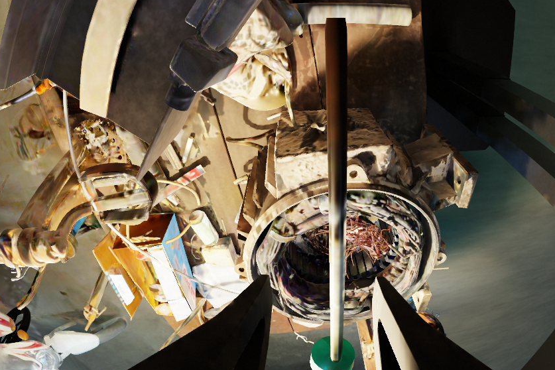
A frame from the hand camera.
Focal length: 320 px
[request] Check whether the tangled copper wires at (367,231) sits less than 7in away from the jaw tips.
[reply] No
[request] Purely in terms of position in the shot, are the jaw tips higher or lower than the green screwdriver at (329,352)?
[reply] Higher
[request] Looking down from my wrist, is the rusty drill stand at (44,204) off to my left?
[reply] Yes
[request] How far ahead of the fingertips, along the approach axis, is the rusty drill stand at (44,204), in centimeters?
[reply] 15.0cm
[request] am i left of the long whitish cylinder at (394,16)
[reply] Yes
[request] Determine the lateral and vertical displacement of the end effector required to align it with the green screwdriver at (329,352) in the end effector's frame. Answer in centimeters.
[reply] 0.3cm to the right and 7.2cm down
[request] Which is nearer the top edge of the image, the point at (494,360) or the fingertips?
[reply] The fingertips
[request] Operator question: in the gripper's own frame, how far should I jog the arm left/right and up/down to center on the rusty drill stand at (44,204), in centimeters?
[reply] 33.7cm to the left and 6.2cm down
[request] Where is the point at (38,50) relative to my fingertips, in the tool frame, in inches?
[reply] 7.0in to the left, 3.9in up and 2.6in forward
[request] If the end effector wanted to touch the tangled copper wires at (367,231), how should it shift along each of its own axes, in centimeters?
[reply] 5.4cm to the right, 16.9cm down and 28.1cm forward
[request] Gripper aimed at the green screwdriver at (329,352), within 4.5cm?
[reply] No
